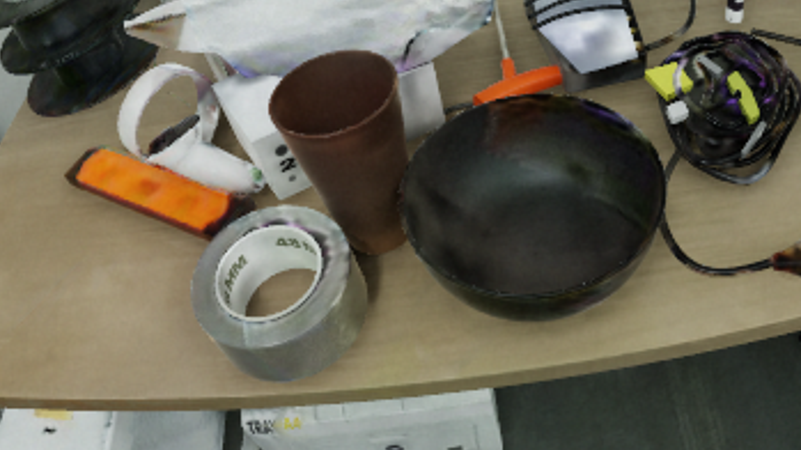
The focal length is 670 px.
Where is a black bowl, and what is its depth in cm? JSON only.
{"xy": [551, 187], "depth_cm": 48.8}
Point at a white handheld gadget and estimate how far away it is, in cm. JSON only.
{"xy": [187, 143], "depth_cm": 53.3}
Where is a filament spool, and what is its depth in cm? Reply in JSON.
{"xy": [88, 24], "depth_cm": 68.2}
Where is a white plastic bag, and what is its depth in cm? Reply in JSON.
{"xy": [395, 24], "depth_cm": 53.5}
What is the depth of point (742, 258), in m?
0.418
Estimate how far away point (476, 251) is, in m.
0.464
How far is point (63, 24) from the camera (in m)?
0.661
